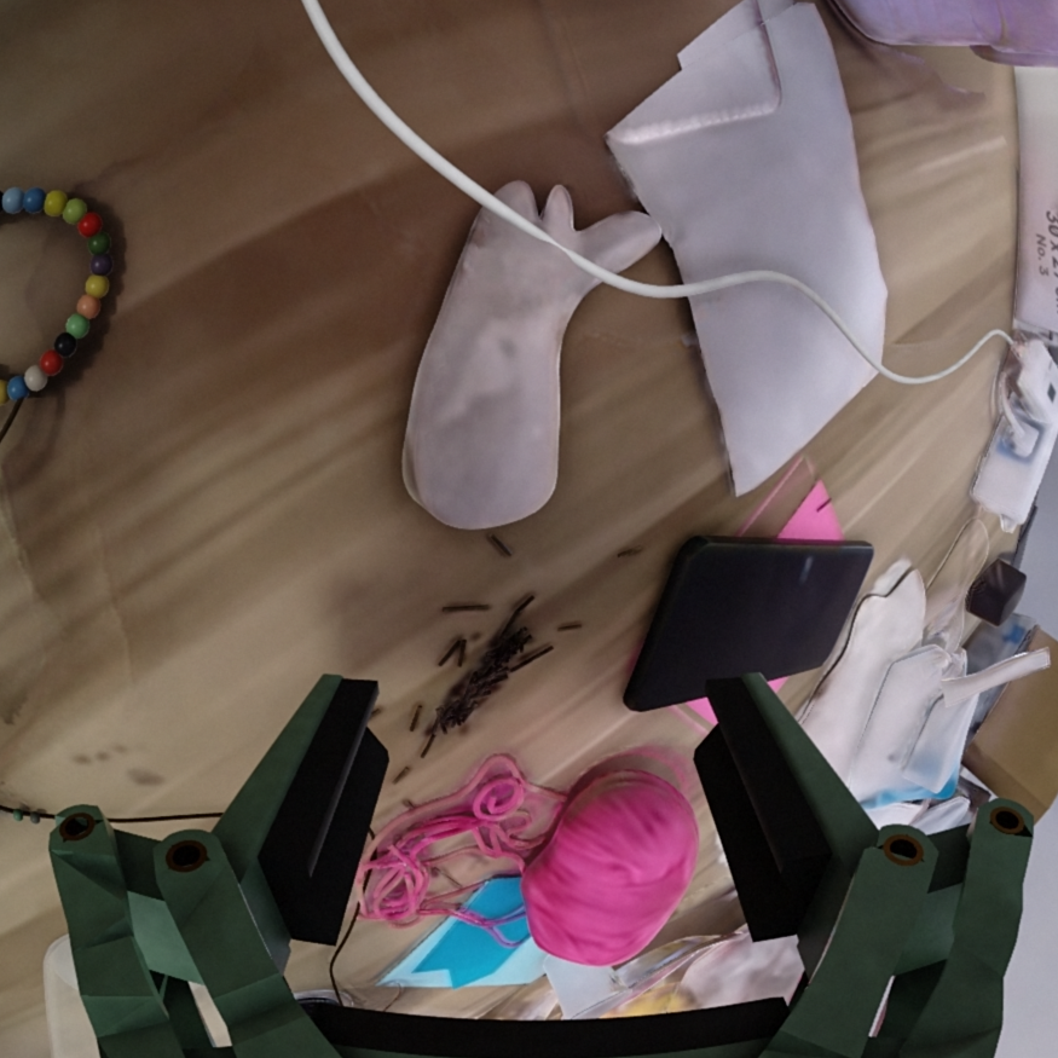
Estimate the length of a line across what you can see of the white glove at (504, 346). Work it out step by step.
Physical size ≈ 7.5 cm
Opposite edges: (463, 528), (530, 234)
Size in the image = √((530 - 463)² + (528 - 234)²) = 302 px
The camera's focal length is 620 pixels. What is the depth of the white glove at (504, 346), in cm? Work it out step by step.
Distance = focal length · physical size / size in the image = 620 · 7.5 / 302 = 15.4 cm
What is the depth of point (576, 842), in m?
0.229
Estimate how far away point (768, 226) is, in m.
0.191
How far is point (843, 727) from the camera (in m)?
0.352
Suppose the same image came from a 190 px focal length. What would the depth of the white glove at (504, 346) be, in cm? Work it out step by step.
Distance = focal length · physical size / size in the image = 190 · 7.5 / 302 = 4.7 cm
